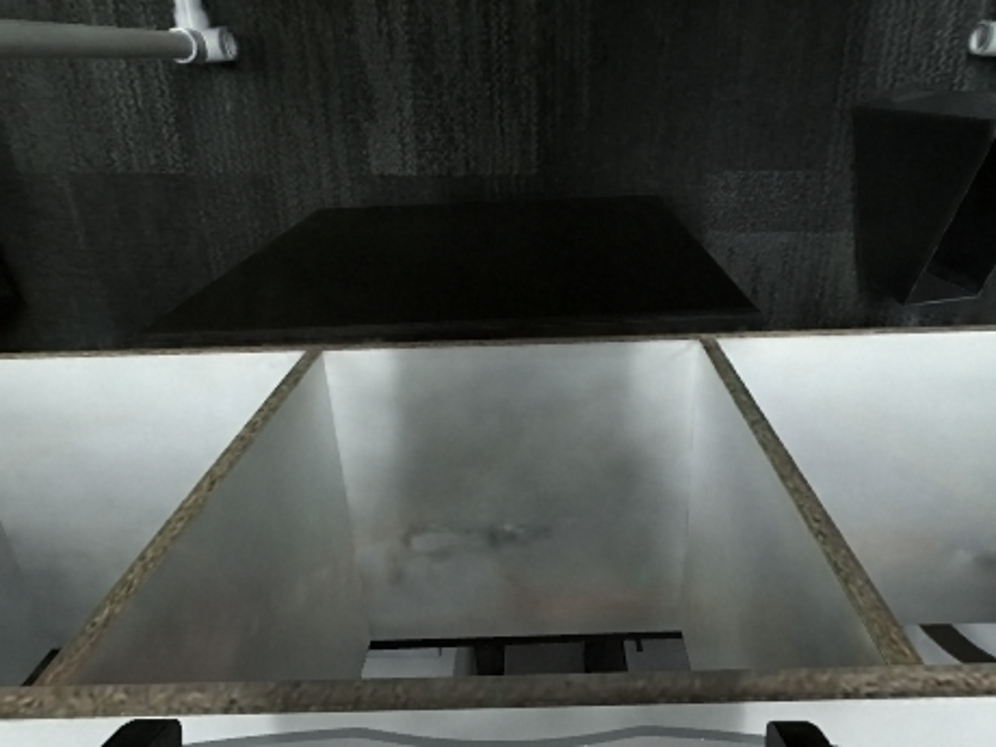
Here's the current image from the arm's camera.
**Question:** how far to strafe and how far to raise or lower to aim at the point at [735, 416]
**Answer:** Right by 0.131 meters, up by 0.009 meters.

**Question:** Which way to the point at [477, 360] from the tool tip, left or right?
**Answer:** Left.

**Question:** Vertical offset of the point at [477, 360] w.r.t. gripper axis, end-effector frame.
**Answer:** Up by 0.039 meters.

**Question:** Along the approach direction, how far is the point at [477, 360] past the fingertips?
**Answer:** ~0.390 meters.

